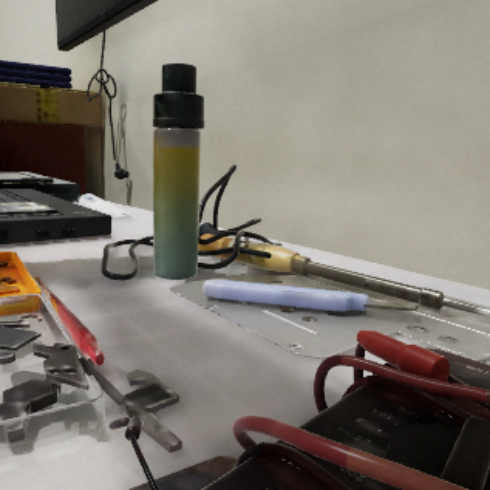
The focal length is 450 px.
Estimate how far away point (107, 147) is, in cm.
113.1
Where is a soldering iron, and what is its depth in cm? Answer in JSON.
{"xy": [343, 275], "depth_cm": 29.8}
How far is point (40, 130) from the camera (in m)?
1.05
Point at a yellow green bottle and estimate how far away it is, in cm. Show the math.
Position in the image: (167, 248)
Edge pixels: (153, 203), (199, 203)
Apparent size = 199 − 153 = 46 px
Physical size ≈ 3.2 cm
Distance = focal length × physical size ÷ apparent size = 450 × 3.2 ÷ 46 = 31.3 cm
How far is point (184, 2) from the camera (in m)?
0.78
